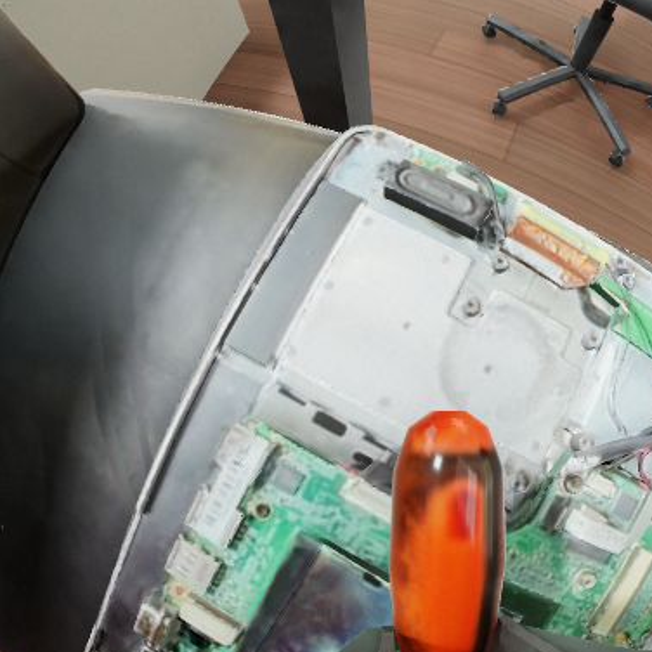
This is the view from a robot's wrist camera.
1. Which is closer to where the photo was taken from, the orange screwdriver @ (441,557) or the surface at (127,309)?
The orange screwdriver @ (441,557).
2. the camera and the surface at (332,63) more than 200 mm apart?
Yes.
3. Measure the orange screwdriver @ (441,557) to the surface at (332,63), straight line. In mm, please.
374 mm.
